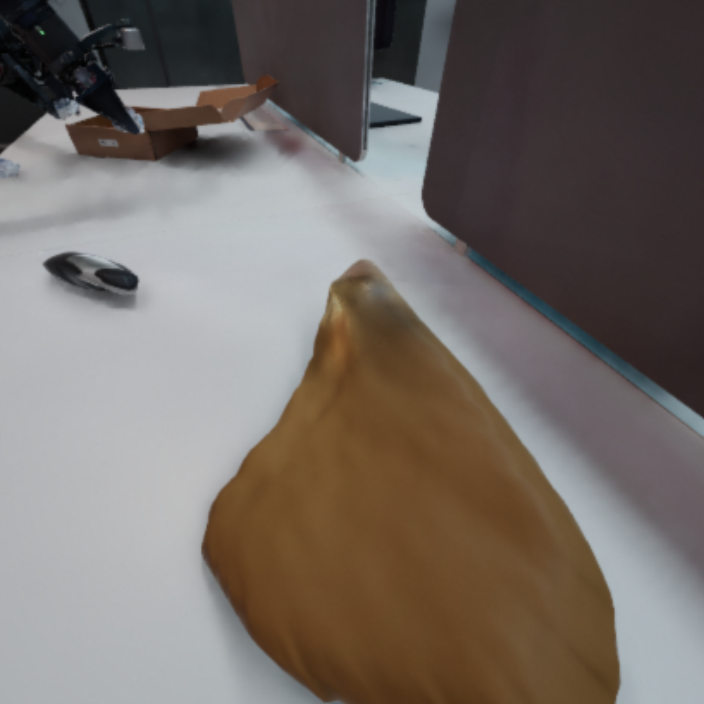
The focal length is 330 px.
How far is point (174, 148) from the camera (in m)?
0.76
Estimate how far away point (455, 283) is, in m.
0.39
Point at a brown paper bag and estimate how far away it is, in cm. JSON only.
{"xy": [360, 477], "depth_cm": 17.1}
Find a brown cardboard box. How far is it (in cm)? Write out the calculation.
Pixel: (166, 136)
Edges: (77, 149), (258, 107)
Size in the image = sqrt((258 - 77)^2 + (149 - 107)^2) = 186 px
Real size ≈ 40.2 cm
Depth = focal length * real size / size in the image = 330 * 40.2 / 186 = 71.3 cm
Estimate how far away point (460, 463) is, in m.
0.15
